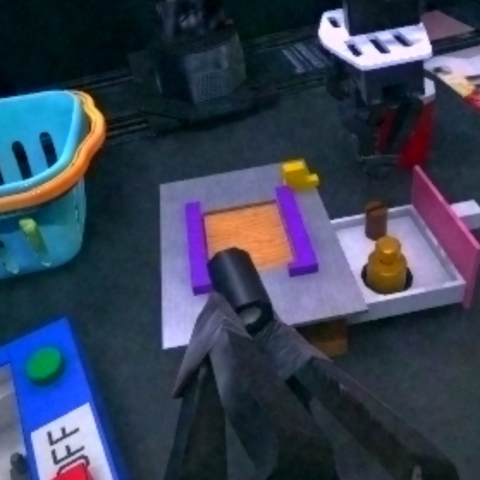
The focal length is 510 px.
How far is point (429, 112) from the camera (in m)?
0.553
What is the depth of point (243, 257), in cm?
20.5
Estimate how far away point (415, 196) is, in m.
0.456
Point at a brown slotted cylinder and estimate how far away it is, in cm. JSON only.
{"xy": [374, 226], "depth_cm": 43.9}
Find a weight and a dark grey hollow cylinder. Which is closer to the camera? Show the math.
Weight: pixel (384, 279), depth ≈ 39.8 cm
Dark grey hollow cylinder: pixel (250, 296), depth ≈ 18.5 cm
Depths: 18.5 < 39.8
Closer: dark grey hollow cylinder
